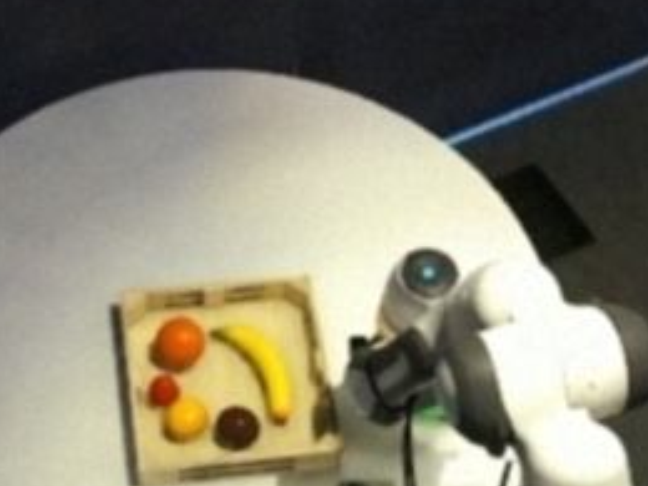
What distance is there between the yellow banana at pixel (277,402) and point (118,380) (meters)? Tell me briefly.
Just about 0.24 m.

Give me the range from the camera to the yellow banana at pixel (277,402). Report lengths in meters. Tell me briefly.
Roughly 2.35 m.

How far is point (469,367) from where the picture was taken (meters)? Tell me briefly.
Maybe 1.59 m.

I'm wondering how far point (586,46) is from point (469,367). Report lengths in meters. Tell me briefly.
Roughly 2.24 m.

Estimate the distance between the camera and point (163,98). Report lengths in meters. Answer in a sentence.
That's 2.73 m.

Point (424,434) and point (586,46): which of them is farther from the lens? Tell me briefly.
Point (586,46), I'd say.

